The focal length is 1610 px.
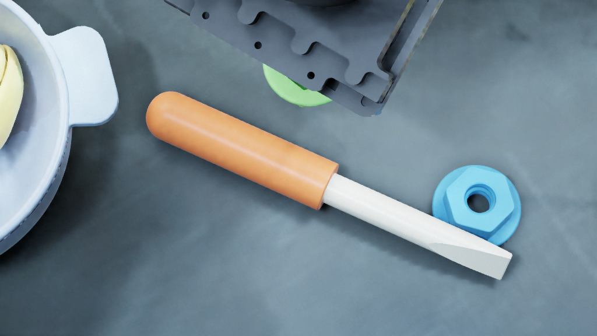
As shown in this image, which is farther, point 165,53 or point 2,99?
point 165,53

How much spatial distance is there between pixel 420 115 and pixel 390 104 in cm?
1.3

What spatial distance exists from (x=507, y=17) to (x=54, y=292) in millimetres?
216

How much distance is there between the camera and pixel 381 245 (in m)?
0.63

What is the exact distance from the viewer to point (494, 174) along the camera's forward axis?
628 millimetres

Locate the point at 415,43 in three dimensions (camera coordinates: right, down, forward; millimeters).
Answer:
(38, -41, 524)

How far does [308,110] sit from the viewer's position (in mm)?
651

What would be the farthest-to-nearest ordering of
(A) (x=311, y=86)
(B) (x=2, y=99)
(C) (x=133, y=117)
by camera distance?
1. (C) (x=133, y=117)
2. (B) (x=2, y=99)
3. (A) (x=311, y=86)

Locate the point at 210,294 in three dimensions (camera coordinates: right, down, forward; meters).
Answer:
(-0.034, 0.049, 0.627)

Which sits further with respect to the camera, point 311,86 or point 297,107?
point 297,107

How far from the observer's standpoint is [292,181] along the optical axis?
622 mm

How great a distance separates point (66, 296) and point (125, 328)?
2.6 cm

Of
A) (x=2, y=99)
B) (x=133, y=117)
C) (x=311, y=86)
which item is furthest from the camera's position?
(x=133, y=117)

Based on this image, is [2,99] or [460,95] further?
[460,95]

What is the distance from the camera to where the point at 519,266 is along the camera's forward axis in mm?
632

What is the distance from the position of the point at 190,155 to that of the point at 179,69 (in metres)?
0.04

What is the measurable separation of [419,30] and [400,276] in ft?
0.46

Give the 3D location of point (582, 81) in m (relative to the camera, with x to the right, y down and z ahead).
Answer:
(0.116, -0.035, 0.656)

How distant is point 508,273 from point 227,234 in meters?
0.11

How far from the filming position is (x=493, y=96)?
0.65 m

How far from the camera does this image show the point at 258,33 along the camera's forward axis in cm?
52.1

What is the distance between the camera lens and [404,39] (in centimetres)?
52.5

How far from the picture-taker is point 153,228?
0.64 metres
